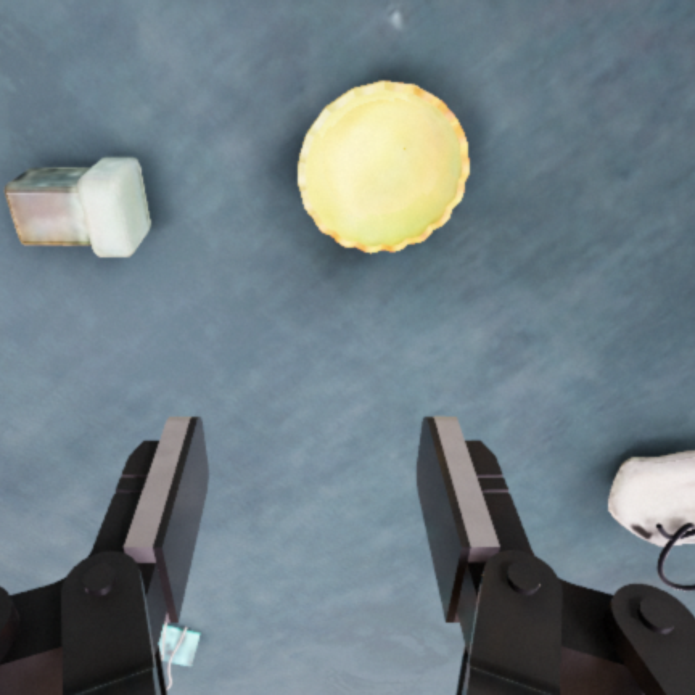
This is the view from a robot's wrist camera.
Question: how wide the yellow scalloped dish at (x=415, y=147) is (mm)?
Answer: roughly 45 millimetres

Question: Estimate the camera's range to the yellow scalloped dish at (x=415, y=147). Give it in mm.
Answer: That's 168 millimetres.

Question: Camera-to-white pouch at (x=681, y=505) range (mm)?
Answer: 229 millimetres.

